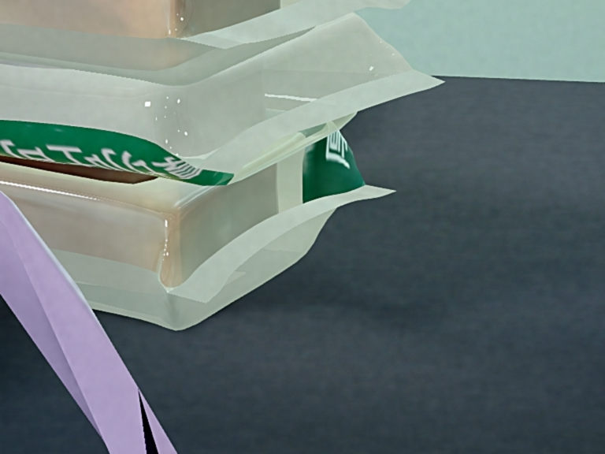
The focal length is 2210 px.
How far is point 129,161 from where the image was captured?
22.08 inches

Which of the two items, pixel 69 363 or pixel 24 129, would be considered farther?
pixel 24 129

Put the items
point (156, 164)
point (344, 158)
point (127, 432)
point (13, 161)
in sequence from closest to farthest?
point (127, 432) < point (156, 164) < point (13, 161) < point (344, 158)

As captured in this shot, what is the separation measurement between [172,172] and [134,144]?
0.040 feet

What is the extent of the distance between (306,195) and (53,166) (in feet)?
0.251

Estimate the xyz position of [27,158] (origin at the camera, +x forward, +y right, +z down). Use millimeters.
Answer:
(584, -73, -18)

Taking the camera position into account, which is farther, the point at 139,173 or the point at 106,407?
the point at 139,173

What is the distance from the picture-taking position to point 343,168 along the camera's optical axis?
64.0 cm

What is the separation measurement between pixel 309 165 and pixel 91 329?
0.435 m

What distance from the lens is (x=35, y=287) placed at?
0.638 ft

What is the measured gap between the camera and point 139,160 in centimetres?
55.8

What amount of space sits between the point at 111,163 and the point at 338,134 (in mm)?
93

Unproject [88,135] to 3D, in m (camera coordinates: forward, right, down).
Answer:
(0.561, -0.054, -0.023)

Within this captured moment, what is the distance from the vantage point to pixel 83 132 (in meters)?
0.561

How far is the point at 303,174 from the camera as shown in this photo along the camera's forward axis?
0.619m

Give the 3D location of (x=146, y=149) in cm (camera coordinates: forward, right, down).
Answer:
(55.2, -3.9, -1.9)

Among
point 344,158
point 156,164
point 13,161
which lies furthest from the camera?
point 344,158

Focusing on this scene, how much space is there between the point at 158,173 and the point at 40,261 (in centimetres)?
36.7

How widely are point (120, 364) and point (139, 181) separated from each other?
0.394 meters

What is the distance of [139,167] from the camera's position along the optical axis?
0.563 meters

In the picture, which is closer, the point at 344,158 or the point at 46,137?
the point at 46,137

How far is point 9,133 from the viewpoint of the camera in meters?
0.576

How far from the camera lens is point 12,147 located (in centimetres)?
58.0
